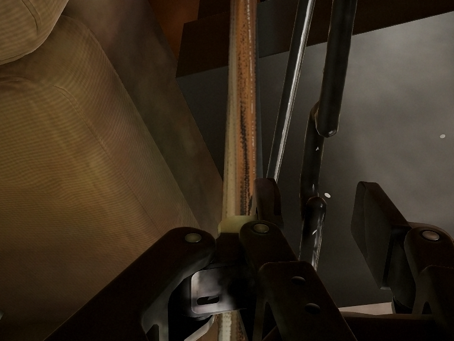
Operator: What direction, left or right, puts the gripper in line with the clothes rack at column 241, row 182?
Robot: I'm going with left.
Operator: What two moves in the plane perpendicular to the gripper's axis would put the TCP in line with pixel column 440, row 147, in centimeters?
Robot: Aligning the claw with pixel column 440, row 147 in the tool frame takes 20.7 cm to the right and 9.4 cm down.
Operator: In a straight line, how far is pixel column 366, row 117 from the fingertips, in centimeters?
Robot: It's 34.7 cm.
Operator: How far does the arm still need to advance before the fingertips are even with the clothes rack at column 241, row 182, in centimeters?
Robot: 9.9 cm ahead.
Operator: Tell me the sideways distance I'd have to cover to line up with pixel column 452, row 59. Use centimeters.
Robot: Close to 17.9 cm to the right.
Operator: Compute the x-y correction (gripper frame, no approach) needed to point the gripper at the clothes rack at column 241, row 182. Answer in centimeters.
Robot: Go 2.4 cm to the left and 3.4 cm down.
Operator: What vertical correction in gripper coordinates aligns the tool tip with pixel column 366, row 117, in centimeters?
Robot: The gripper's vertical error to pixel column 366, row 117, expressed in its own frame, is 5.5 cm down.
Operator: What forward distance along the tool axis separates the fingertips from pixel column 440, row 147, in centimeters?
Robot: Around 34.0 cm forward.
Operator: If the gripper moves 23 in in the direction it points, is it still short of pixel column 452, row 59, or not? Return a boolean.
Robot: false
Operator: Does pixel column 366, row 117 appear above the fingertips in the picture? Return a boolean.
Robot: True.
